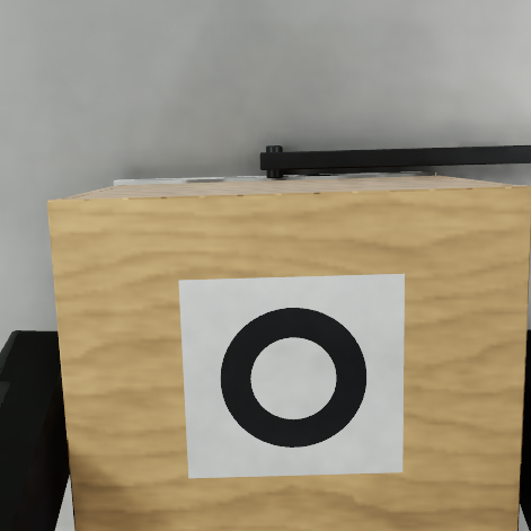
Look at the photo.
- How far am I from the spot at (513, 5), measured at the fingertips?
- 9.8 cm
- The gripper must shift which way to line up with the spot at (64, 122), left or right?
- left
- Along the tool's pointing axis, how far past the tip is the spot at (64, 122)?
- 5.1 cm
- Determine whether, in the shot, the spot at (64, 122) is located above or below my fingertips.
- above
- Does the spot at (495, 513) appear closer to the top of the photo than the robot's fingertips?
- no
